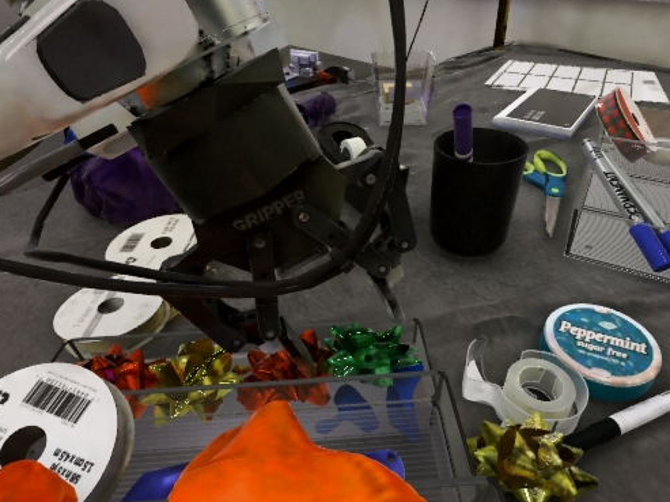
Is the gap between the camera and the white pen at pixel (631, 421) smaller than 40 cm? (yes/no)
yes

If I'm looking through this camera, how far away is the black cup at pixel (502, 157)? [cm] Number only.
41.9

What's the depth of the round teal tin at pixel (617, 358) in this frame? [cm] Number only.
29.0

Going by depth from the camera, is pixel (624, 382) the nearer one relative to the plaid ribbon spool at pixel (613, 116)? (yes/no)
yes

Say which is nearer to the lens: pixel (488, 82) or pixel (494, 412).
pixel (494, 412)

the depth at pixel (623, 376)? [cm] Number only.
27.8

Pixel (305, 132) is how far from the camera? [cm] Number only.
21.5

